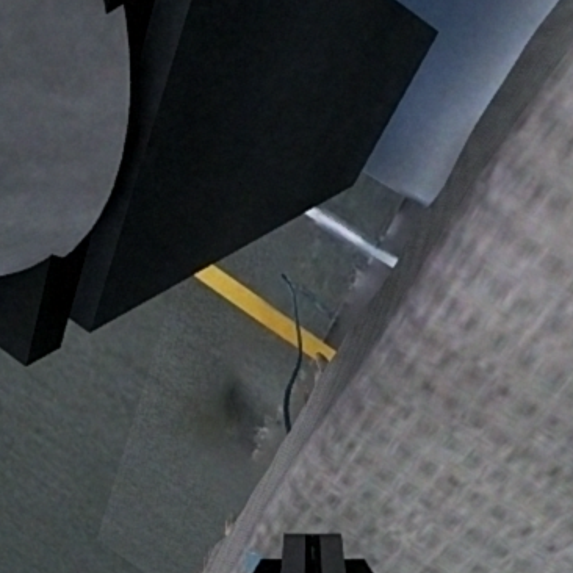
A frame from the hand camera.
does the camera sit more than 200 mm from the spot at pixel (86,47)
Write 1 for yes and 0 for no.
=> 0
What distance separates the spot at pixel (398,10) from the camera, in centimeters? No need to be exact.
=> 29
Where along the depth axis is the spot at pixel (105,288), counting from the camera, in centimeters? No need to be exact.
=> 18
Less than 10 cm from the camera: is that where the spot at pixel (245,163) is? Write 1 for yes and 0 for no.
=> 0
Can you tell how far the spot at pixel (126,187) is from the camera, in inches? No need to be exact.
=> 6
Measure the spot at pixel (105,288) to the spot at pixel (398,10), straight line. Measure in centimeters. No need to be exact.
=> 22
